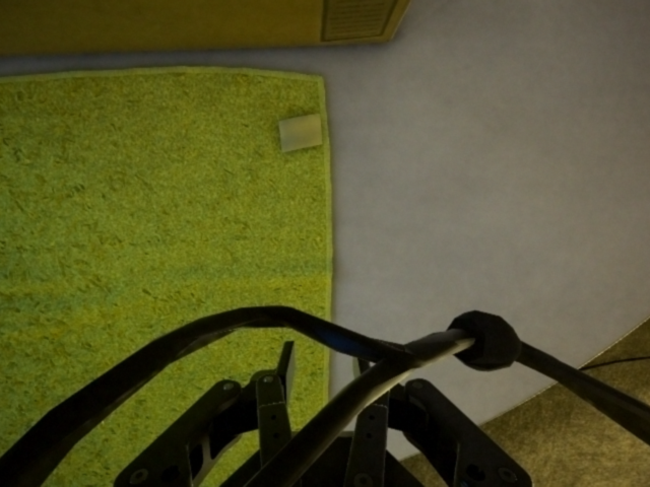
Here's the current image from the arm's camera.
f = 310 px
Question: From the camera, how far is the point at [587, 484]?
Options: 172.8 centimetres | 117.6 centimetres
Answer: 117.6 centimetres

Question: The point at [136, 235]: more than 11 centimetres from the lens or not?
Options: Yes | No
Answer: Yes

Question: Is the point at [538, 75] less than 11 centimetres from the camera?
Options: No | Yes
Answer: No

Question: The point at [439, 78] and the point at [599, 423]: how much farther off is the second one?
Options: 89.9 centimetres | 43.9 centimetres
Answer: 89.9 centimetres

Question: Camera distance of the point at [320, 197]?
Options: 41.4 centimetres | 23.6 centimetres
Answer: 23.6 centimetres

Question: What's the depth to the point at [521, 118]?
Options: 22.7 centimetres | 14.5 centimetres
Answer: 22.7 centimetres

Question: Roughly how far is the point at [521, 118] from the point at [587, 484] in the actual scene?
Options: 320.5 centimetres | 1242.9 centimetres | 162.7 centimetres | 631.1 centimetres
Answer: 162.7 centimetres

